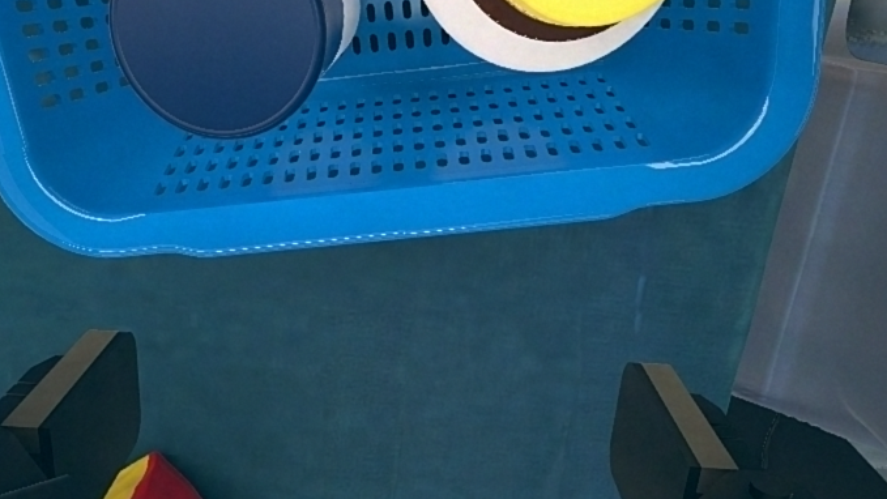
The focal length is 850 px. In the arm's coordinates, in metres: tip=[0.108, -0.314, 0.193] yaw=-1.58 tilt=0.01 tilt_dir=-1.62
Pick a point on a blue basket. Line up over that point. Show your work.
Blue basket: at (76, 184)
Spot straight below the gripper: (392, 202)
Error right in the image ≈ -0.108 m
Error up in the image ≈ -0.003 m
Image right, in the arm's axes = (cos(yaw), sin(yaw)) = (cos(-1.58), sin(-1.58)) = (-0.009, -1.000)
Image up, in the arm's axes = (-sin(yaw), cos(yaw)) = (1.000, -0.009)
Move = error right × image right + error up × image up = -0.108 × (-0.009, -1.000) + (-0.003) × (1.000, -0.009) = (-0.002, 0.108) m
Goal = tip + move = (0.108, -0.314) + (-0.002, 0.108) = (0.106, -0.206) m
Length of the move = √((-0.002)² + 0.108²) = 0.108 m
Lined up to begin with (within 0.02 m)? 0.108 ≥ 0.02, so no
